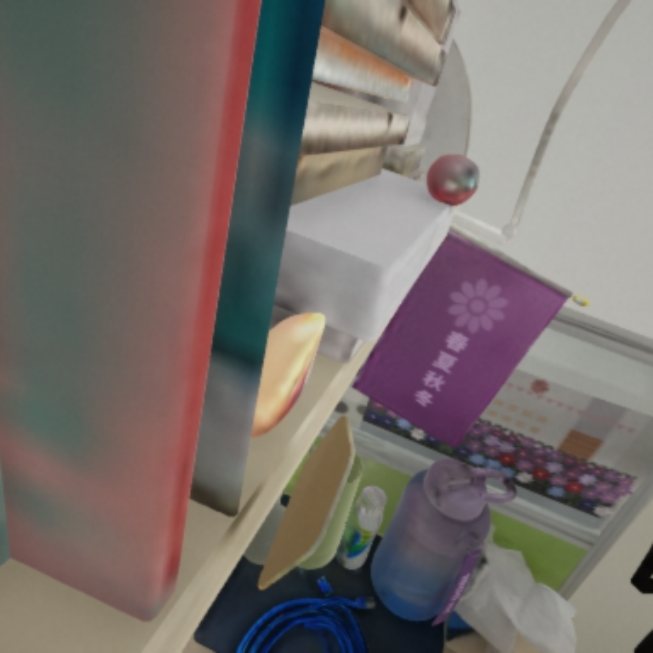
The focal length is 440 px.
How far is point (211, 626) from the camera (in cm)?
51.1
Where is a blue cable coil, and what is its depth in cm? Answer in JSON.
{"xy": [366, 604], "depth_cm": 57.4}
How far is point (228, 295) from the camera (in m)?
0.072
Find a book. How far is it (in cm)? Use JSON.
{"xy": [58, 124], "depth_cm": 4.6}
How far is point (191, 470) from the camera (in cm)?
7.0
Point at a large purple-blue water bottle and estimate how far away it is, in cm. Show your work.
Location: (415, 548)
Edge pixels: (386, 529), (474, 569)
Size in pixels = sqrt((474 - 386)^2 + (569 - 529)^2) = 97 px
Actual size ≈ 12.5 cm
Distance = focal length * actual size / size in pixels = 440 * 12.5 / 97 = 56.7 cm
